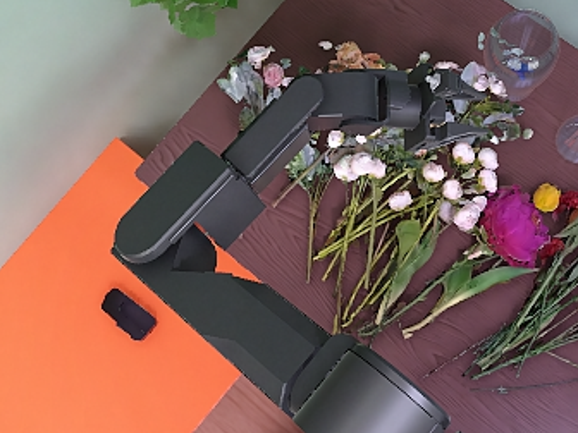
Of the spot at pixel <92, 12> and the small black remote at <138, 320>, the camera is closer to the spot at pixel <92, 12>.
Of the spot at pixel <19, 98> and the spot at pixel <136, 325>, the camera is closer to the spot at pixel <19, 98>.
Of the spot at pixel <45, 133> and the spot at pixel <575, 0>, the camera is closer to the spot at pixel <575, 0>.
